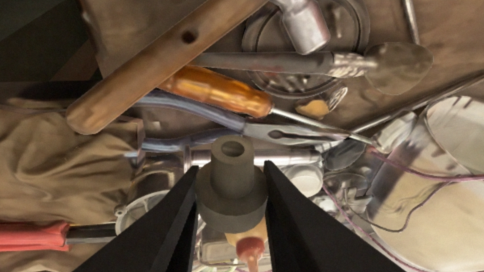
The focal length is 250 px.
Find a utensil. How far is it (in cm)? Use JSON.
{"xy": [378, 63], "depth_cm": 17.3}
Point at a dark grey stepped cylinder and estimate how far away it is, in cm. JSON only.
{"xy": [239, 184], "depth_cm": 9.1}
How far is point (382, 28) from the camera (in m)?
0.186
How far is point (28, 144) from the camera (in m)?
0.181
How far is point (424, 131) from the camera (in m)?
0.201
